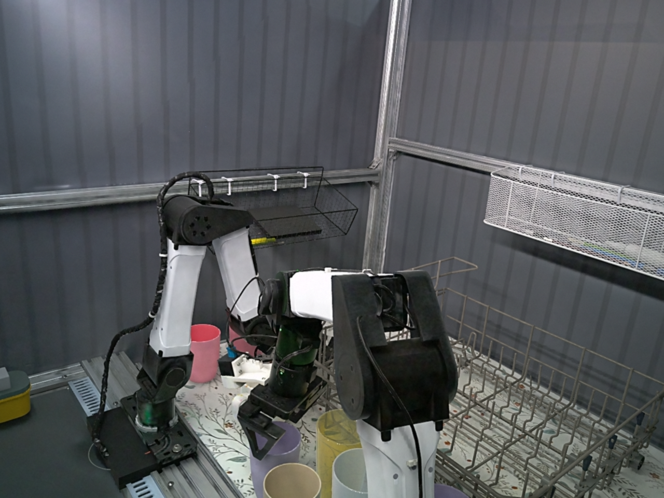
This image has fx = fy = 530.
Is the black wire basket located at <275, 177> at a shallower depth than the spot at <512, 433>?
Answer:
no
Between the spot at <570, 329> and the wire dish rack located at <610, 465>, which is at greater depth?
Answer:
the spot at <570, 329>
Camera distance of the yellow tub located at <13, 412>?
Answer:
93.9 centimetres
